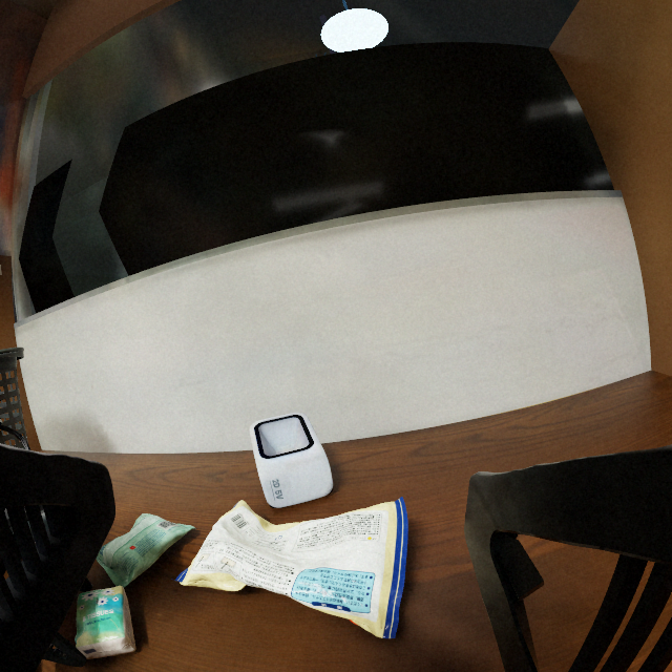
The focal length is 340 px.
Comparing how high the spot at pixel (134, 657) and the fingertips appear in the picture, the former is lower.
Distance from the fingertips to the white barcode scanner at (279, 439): 43 cm.
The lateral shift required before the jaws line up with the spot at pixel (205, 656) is 8 cm left.
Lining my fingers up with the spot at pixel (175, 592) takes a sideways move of 14 cm left.
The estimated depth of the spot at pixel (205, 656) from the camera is 16 cm.
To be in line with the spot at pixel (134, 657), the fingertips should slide 14 cm left.
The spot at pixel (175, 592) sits 23 cm from the camera.
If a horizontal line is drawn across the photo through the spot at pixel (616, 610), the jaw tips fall above it.
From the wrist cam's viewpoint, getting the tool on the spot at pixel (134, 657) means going down.
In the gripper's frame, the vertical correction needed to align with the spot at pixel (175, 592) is 20 cm down.
